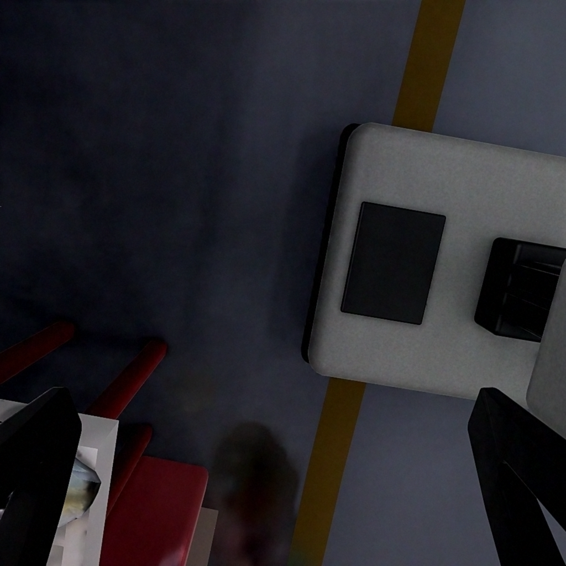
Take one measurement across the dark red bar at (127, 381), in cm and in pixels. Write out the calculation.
True size ≈ 4.6 cm
Endpoints: (119, 374), (137, 391)
Size in the image = √((137 - 119)² + (391 - 374)²) = 25 px
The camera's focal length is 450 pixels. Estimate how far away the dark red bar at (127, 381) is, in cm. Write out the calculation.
Depth = focal length × true size / size in the image = 450 × 4.6 / 25 = 82.8 cm
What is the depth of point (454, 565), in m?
1.13
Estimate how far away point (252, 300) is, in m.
1.01
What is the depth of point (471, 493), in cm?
109.5
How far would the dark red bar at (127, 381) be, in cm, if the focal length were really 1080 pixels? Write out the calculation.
Depth = focal length × true size / size in the image = 1080 × 4.6 / 25 = 198.7 cm
